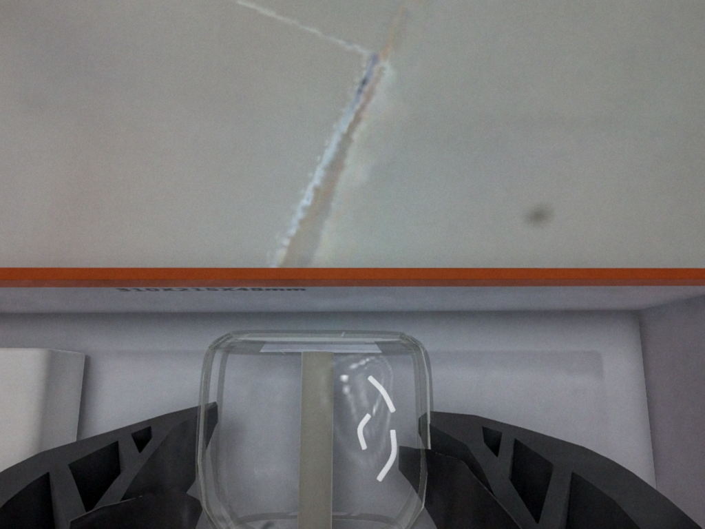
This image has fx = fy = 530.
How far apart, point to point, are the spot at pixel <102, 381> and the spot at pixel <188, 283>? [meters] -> Looks like 0.055 m.
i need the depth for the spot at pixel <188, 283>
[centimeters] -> Approximately 10.1 cm.
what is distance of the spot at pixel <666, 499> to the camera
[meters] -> Looks like 0.073 m.
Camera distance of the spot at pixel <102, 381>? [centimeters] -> 13.6 cm or so.
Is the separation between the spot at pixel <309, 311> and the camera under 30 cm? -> Yes
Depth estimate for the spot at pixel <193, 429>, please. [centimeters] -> Roughly 10.6 cm.
